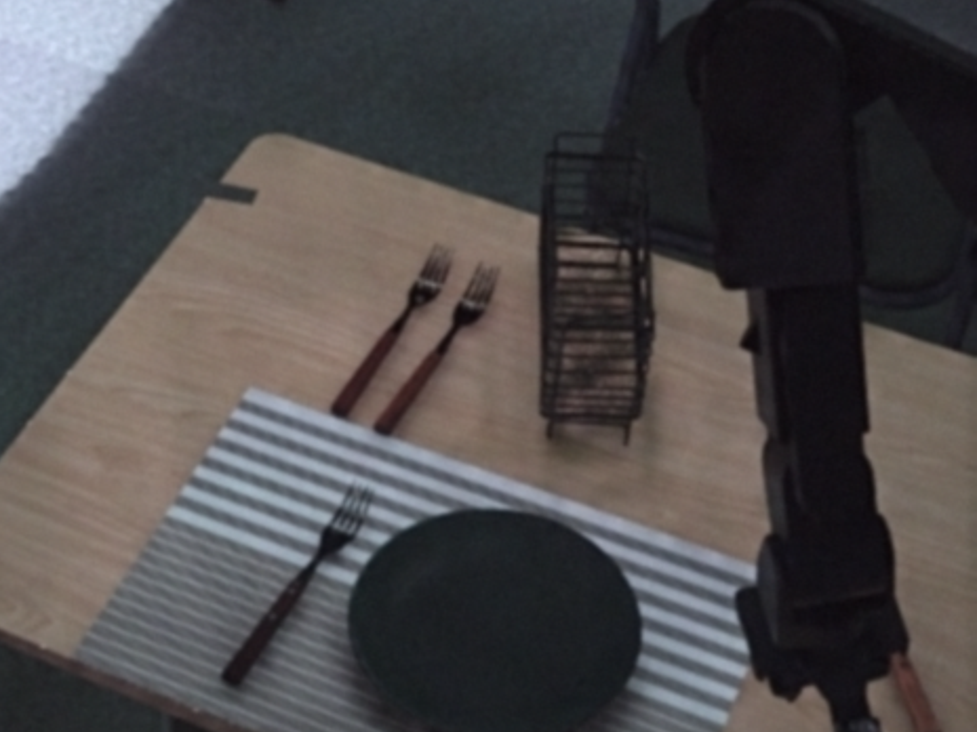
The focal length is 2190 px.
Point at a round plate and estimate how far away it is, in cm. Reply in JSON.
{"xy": [474, 642], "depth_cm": 159.5}
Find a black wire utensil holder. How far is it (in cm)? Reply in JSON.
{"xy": [546, 314], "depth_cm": 170.6}
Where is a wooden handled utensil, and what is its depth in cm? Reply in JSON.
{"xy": [396, 404], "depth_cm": 175.5}
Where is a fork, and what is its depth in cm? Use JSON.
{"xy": [232, 672], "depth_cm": 157.2}
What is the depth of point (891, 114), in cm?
228.6
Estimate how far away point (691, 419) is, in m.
1.760
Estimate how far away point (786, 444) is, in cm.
132.6
